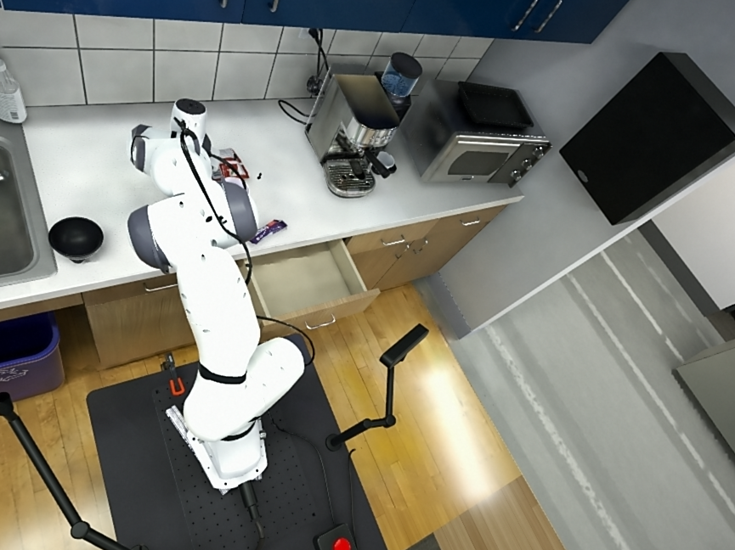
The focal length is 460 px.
The z-distance from the camera to the silver espresso machine at (353, 102) is one hundred forty-six centimetres.
The distance from the camera to the toaster oven at (459, 139) is one hundred sixty-six centimetres.
In camera coordinates, the spot at pixel (339, 392) has a depth of two hundred twenty centimetres.
Taking depth into account, the cabinet door at (149, 333) and the black baking tray at (490, 109) are one hundred fifty-six centimetres apart.
